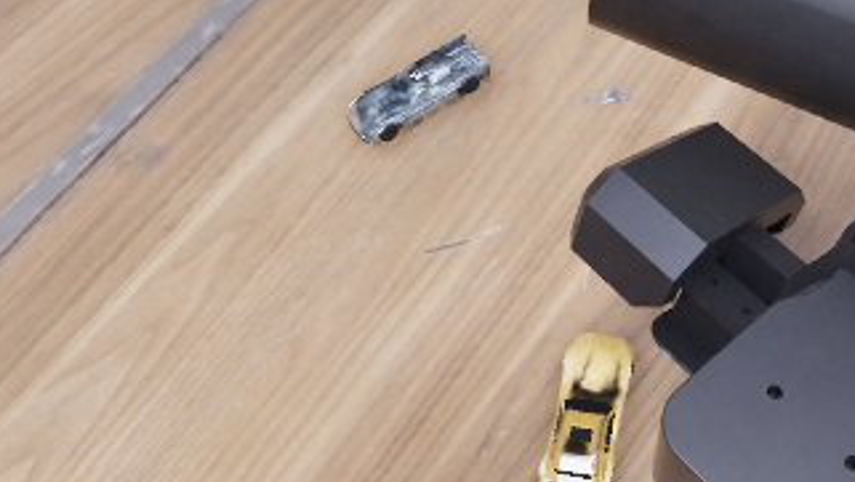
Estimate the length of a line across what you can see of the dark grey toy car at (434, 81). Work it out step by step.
Real size: about 7.6 cm
Opposite edges: (352, 130), (483, 53)
Apparent size = sqrt((483 - 352)^2 + (130 - 53)^2) = 152 px
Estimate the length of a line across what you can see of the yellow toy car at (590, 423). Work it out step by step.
Real size: about 2.6 cm
Opposite edges: (554, 417), (617, 429)
Apparent size = sqrt((617 - 554)^2 + (429 - 417)^2) = 64 px
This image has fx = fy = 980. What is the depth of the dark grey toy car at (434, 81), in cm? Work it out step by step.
Distance from the camera = focal length * real size / apparent size = 980 * 7.6 / 152 = 49.0 cm
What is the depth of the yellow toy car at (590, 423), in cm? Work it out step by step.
Distance from the camera = focal length * real size / apparent size = 980 * 2.6 / 64 = 39.8 cm
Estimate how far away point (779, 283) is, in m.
0.262
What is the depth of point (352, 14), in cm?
53.1
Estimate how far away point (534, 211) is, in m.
0.461
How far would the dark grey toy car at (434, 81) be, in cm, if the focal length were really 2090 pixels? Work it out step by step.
Distance from the camera = focal length * real size / apparent size = 2090 * 7.6 / 152 = 104.5 cm
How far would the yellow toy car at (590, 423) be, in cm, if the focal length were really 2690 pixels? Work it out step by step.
Distance from the camera = focal length * real size / apparent size = 2690 * 2.6 / 64 = 109.3 cm
